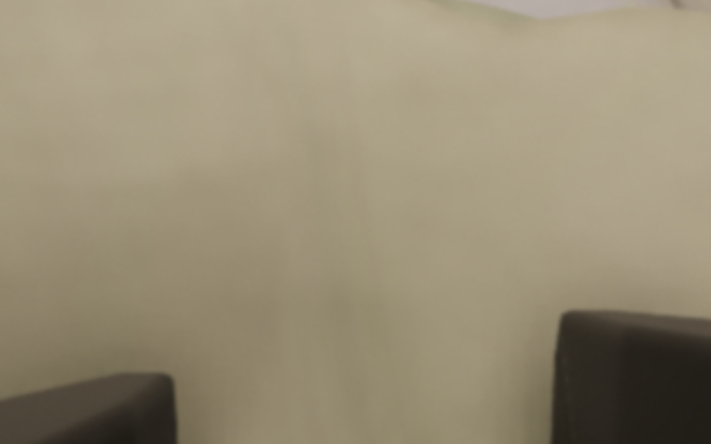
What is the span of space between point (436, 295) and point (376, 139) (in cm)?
1.0

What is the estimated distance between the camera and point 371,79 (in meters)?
0.11

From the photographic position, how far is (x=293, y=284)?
0.344ft

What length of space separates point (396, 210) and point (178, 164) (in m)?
0.01

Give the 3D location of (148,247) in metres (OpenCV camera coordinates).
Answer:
(-0.011, 0.001, 0.105)

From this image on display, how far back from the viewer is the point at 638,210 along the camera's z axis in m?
0.10

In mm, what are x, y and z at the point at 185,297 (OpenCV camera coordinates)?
(-9, 4, 104)

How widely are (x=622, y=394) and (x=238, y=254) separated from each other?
0.05 m

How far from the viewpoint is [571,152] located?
106 mm

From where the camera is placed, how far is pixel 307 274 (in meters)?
0.10

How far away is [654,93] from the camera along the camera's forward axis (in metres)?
0.11

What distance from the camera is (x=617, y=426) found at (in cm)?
6.2

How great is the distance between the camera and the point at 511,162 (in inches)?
4.16

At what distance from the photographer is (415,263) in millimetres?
104

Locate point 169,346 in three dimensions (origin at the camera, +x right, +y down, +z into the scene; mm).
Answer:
(-10, 7, 103)
